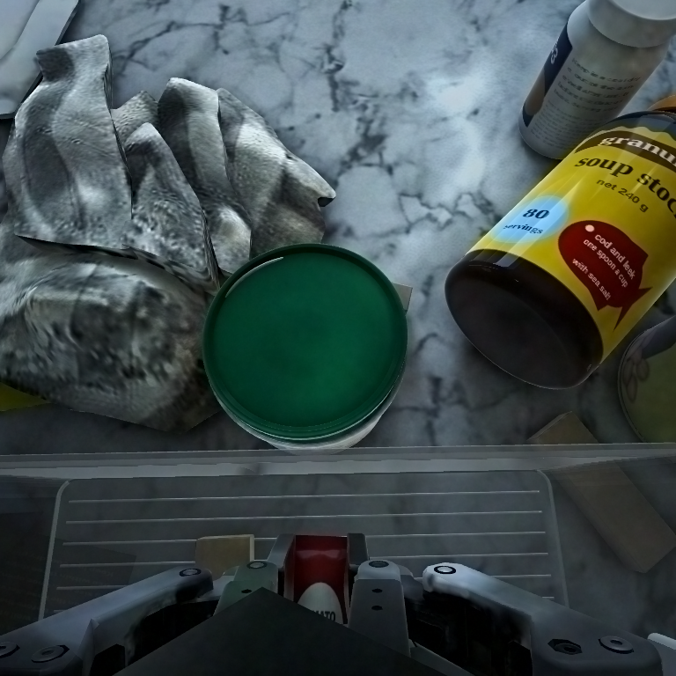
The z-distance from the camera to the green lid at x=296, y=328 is 203 mm.
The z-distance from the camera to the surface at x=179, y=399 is 231 mm.
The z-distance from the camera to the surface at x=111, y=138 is 253 mm.
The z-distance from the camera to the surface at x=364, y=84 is 327 mm.
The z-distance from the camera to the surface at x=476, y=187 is 304 mm.
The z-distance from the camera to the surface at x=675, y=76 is 332 mm.
